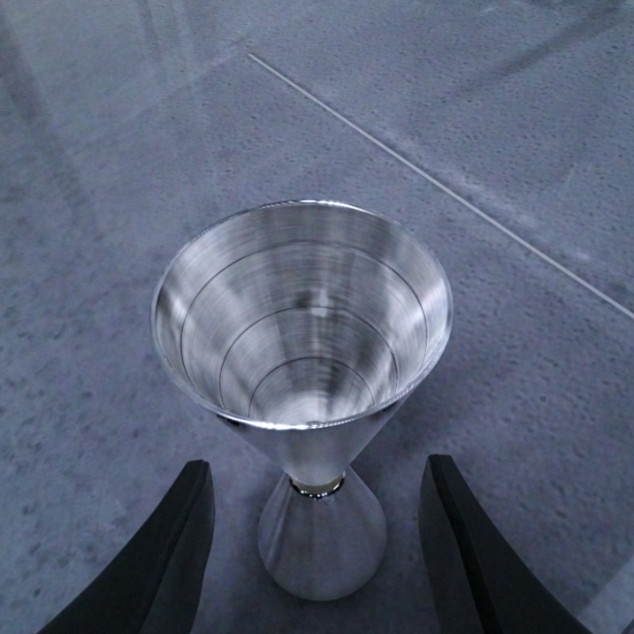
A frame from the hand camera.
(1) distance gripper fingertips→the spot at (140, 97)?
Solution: The gap between the jaw tips and the spot at (140, 97) is about 297 mm.
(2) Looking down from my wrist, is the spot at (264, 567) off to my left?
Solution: Yes.
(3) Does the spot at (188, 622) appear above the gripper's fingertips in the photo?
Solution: No.
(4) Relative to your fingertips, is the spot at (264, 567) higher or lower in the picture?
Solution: The spot at (264, 567) is lower in the picture.
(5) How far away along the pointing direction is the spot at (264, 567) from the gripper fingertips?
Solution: Projected onto the approach axis, the distance from the fingertips to the spot at (264, 567) comes to 6 mm.
